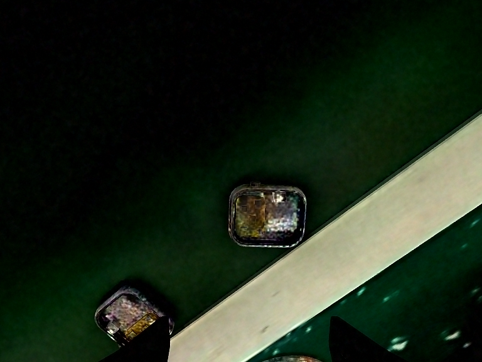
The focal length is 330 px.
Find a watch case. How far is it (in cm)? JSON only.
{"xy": [262, 220], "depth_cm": 19.8}
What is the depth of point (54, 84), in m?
0.183
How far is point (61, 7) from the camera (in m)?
0.173
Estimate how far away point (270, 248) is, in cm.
21.1
